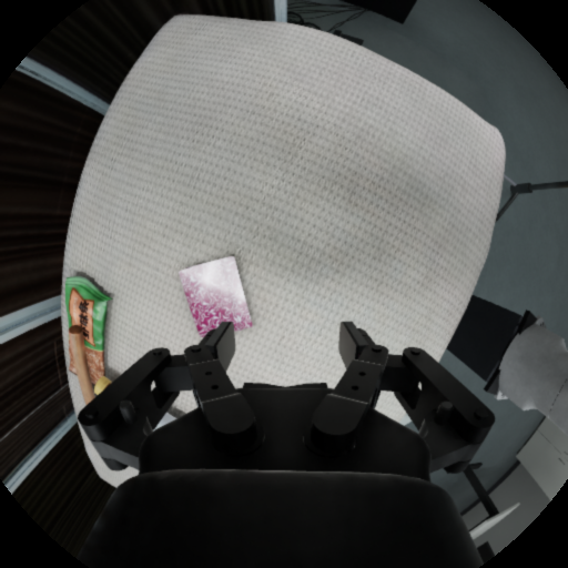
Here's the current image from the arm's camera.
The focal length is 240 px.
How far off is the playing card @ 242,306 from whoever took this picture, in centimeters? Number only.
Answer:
27.1
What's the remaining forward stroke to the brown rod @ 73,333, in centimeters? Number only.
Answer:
8.3
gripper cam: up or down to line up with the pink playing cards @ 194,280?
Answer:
up
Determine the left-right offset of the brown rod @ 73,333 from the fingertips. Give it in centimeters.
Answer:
31.5 to the left
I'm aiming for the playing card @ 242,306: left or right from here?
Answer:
left
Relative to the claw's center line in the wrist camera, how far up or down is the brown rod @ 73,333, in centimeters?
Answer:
6.0 down
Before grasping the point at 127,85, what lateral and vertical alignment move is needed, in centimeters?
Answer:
23.4 to the left, 30.4 up
